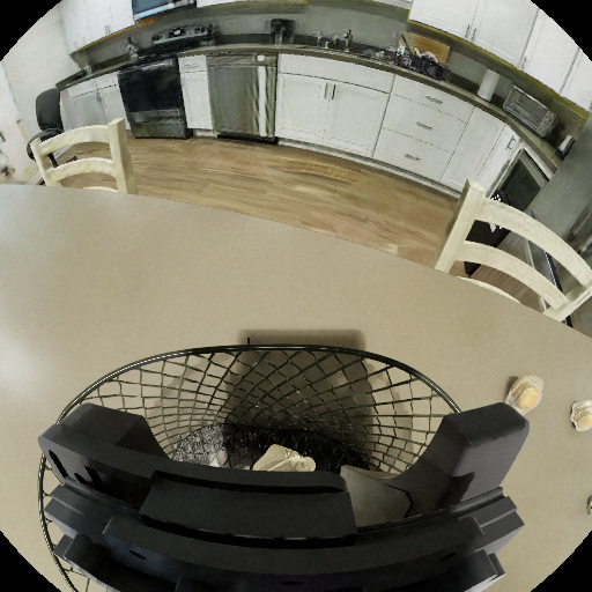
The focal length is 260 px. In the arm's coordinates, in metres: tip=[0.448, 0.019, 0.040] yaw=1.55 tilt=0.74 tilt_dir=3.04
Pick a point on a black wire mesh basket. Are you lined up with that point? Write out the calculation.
Black wire mesh basket: at (323, 446)
Spot straight below the gripper: (294, 470)
Gap right in the picture ≈ 0.023 m
Gap up in the picture ≈ 0.014 m
Picture right, in the arm's axes = (cos(yaw), sin(yaw)) = (cos(1.55), sin(1.55)) = (0.021, 1.000)
Picture up, in the arm's axes = (-sin(yaw), cos(yaw)) = (-1.000, 0.021)
Move = gap right × picture right + gap up × picture up = 0.023 × (0.021, 1.000) + 0.014 × (-1.000, 0.021) = (-0.014, 0.023) m
New position = tip + move = (0.448, 0.019) + (-0.014, 0.023) = (0.434, 0.042) m
Distance to move = √((-0.014)² + 0.023²) = 0.027 m
Lined up (within 0.02 m)? 0.027 ≥ 0.02, so no
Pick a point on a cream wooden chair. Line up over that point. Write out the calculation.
Cream wooden chair: at (448, 253)
Spot straight below the gripper: (294, 470)
Gap right in the picture ≈ 0.288 m
Gap up in the picture ≈ 0.300 m
Picture right, in the arm's axes = (cos(yaw), sin(yaw)) = (cos(1.55), sin(1.55)) = (0.021, 1.000)
Picture up, in the arm's axes = (-sin(yaw), cos(yaw)) = (-1.000, 0.021)
Move = gap right × picture right + gap up × picture up = 0.288 × (0.021, 1.000) + 0.300 × (-1.000, 0.021) = (-0.294, 0.294) m
New position = tip + move = (0.448, 0.019) + (-0.294, 0.294) = (0.154, 0.313) m
Distance to move = √((-0.294)² + 0.294²) = 0.416 m
Lined up already (within 0.02 m)? 0.416 ≥ 0.02, so no
